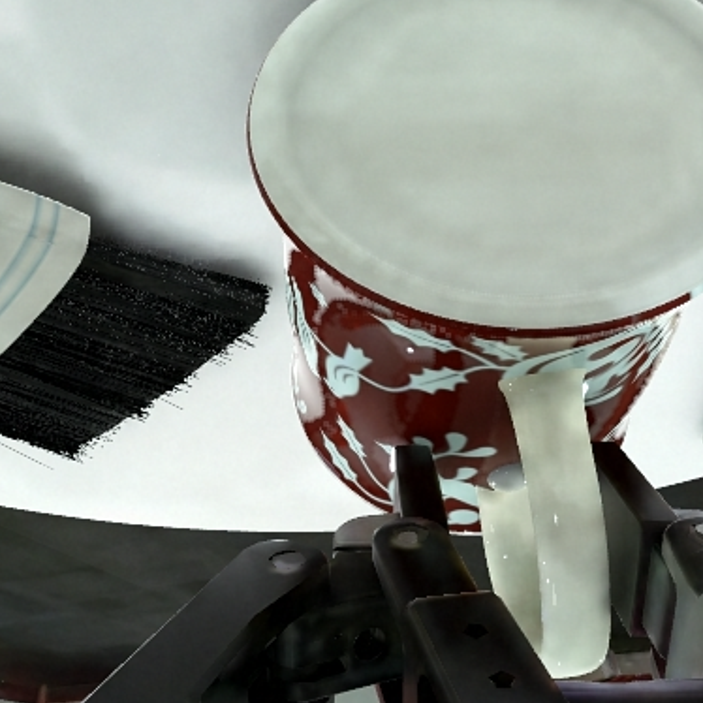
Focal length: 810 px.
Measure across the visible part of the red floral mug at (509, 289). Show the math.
Physical size ≈ 7.8 cm
Endpoints: (261, 195), (667, 350)
Size in the image = √((667 − 261)² + (350 − 195)²) = 435 px
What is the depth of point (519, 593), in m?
0.179
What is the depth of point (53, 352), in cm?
26.7
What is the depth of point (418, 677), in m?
0.099
